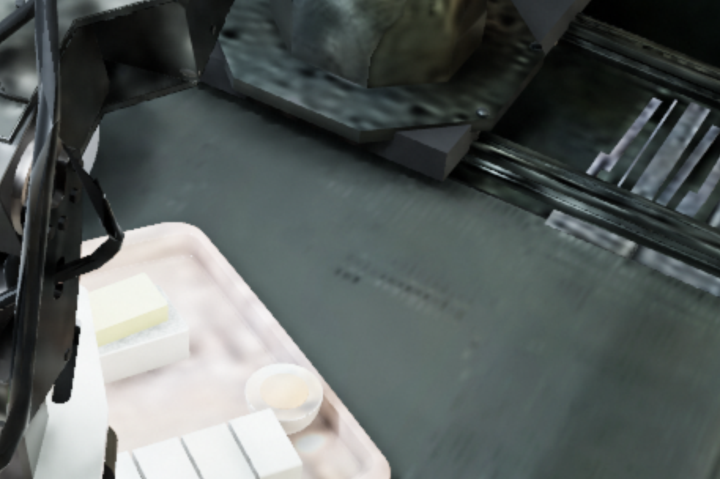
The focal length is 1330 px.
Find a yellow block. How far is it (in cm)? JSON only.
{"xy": [144, 311], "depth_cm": 65.5}
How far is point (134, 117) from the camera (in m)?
0.81
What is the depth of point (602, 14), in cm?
102.8
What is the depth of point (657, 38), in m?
1.01
